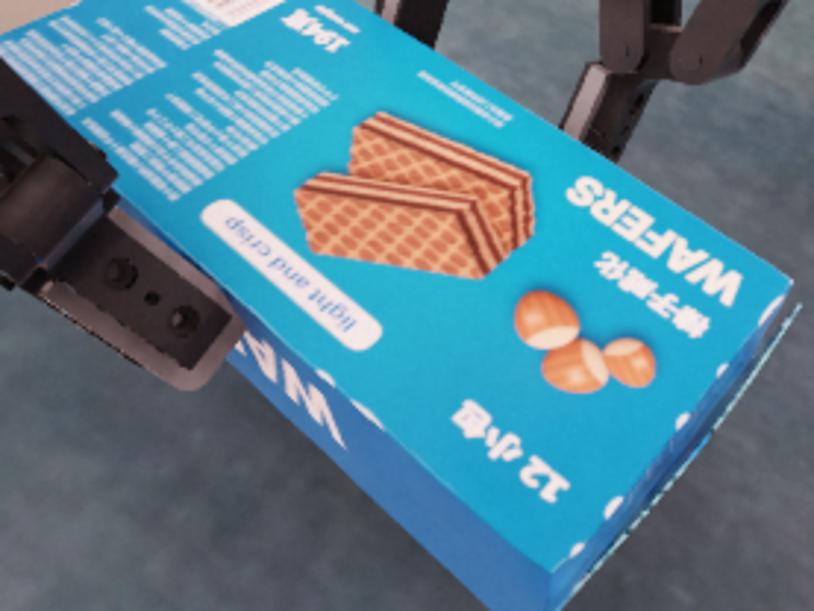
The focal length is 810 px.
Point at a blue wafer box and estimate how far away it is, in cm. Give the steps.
Position in the image: (298, 118)
Edge pixels: (238, 367), (496, 91)
Apparent size = sqrt((496 - 238)**2 + (367 - 91)**2) = 378 px
True size ~ 9.8 cm
Depth = focal length * true size / apparent size = 810 * 9.8 / 378 = 21.0 cm
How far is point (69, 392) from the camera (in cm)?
29.2
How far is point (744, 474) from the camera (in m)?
0.28
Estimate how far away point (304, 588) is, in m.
0.26
